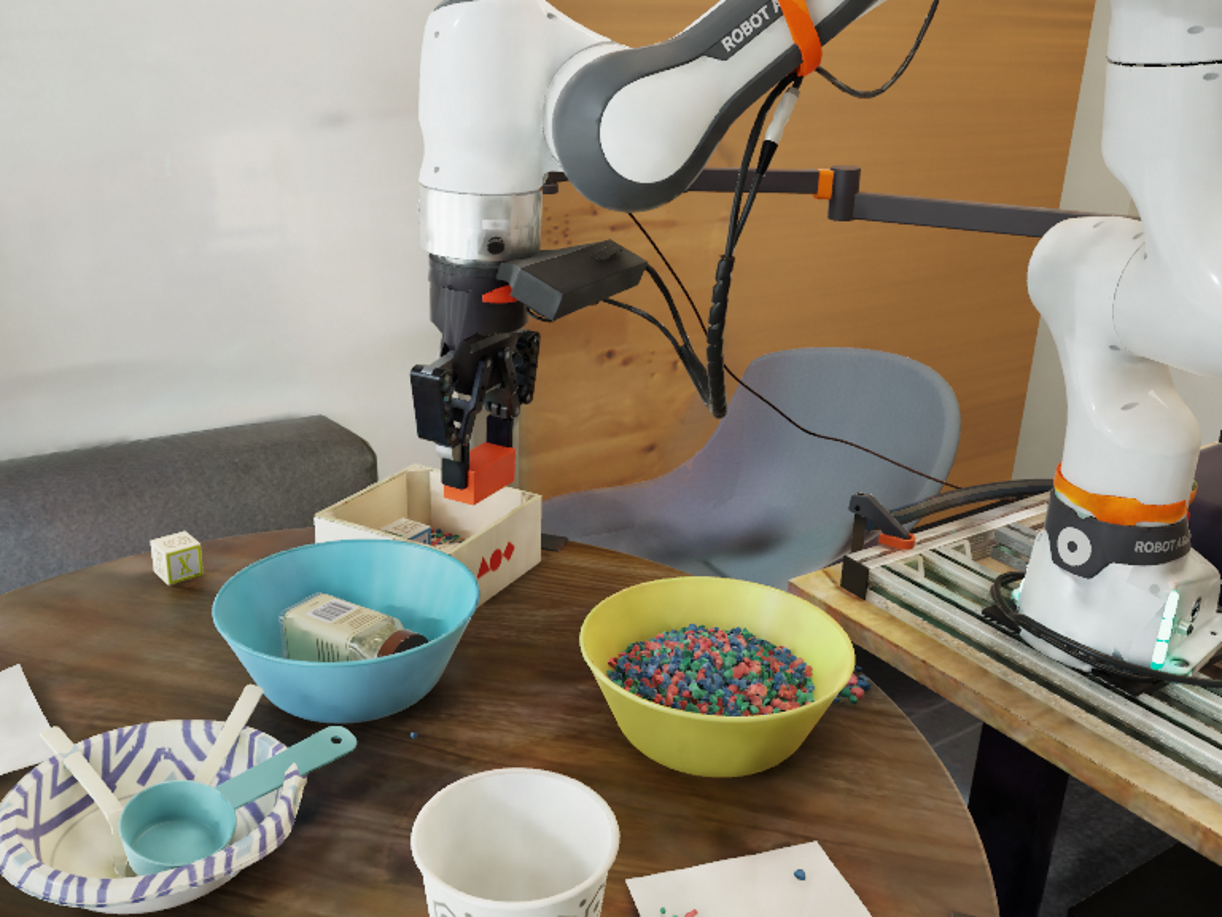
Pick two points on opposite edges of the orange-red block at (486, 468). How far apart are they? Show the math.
Physical span ≈ 6.8 cm
Opposite edges: (444, 494), (515, 452)
Span in the image = √((515 - 444)² + (494 - 452)²) = 82 px
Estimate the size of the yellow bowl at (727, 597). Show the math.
Physical span ≈ 16.2 cm
Opposite edges: (595, 676), (851, 676)
Span in the image = 851 - 595 = 256 px
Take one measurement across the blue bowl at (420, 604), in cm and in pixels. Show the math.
Physical span ≈ 15.9 cm
Opposite edges: (218, 630), (464, 630)
Span in the image = 464 - 218 = 246 px
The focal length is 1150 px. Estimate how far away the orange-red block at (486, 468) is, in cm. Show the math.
Distance from the camera = focal length × physical span / span in the image = 1150 × 6.8 / 82 = 95.4 cm
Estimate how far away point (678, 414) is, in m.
2.887
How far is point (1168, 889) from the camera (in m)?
1.821
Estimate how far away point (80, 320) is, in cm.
200.3
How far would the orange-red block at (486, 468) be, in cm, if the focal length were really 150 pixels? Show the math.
Distance from the camera = focal length × physical span / span in the image = 150 × 6.8 / 82 = 12.4 cm
